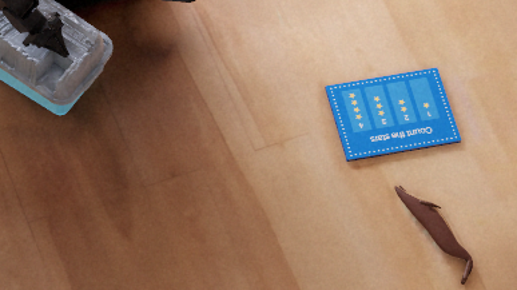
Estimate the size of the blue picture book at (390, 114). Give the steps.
Physical size ≈ 30.8 cm
Edge pixels: (335, 124), (449, 104)
Size in the image = √((449 - 335)² + (124 - 104)²) = 116 px
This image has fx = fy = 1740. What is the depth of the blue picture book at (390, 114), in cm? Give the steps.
Distance from the camera = focal length × physical size / size in the image = 1740 × 30.8 / 116 = 462.0 cm
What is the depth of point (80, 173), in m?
4.389
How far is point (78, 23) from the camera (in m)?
4.327
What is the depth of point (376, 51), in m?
4.585
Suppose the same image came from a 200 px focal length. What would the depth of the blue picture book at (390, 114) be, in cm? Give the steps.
Distance from the camera = focal length × physical size / size in the image = 200 × 30.8 / 116 = 53.1 cm
